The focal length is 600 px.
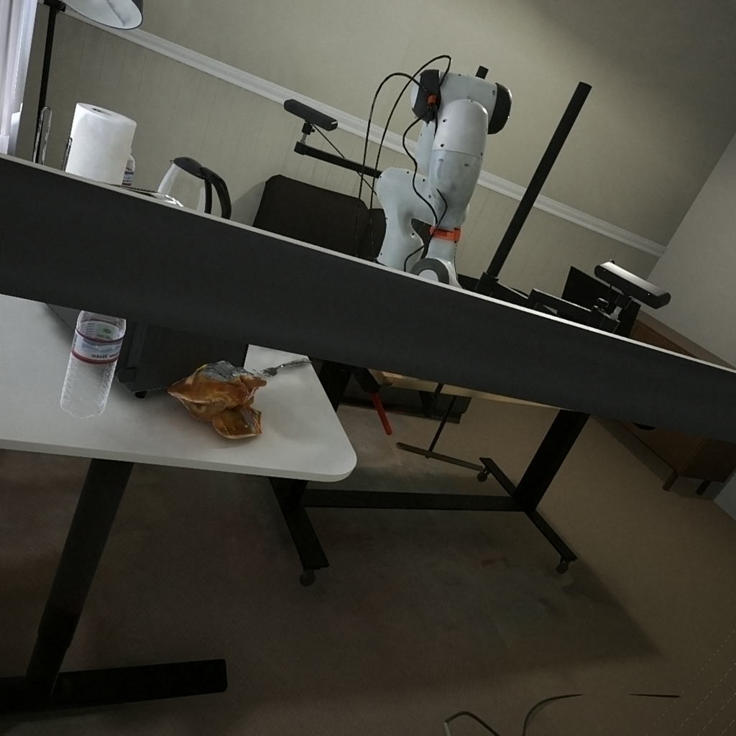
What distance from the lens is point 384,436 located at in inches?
110.30

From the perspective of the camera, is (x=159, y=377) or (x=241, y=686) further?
(x=241, y=686)

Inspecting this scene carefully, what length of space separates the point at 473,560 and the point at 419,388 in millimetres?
985

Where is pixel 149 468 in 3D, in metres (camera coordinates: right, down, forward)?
(-0.721, 0.332, 1.987)

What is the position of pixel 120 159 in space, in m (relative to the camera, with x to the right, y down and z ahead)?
(-0.633, -0.532, 1.536)

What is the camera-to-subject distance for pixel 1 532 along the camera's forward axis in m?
1.553

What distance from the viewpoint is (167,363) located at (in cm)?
97.0

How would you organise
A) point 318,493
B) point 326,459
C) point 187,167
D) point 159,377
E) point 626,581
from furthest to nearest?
point 626,581, point 318,493, point 187,167, point 326,459, point 159,377

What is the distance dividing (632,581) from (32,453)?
7.650 ft

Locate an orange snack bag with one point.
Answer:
(234, 394)

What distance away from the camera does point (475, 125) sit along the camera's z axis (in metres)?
1.200

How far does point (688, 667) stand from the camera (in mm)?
2160

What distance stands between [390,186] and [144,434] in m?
0.959

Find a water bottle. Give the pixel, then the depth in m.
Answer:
[83, 376], 0.850 m

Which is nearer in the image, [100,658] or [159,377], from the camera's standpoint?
[159,377]

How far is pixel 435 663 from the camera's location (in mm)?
1727

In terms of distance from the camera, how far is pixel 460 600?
78.88 inches

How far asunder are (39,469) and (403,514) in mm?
1258

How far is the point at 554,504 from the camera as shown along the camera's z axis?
2.861 metres
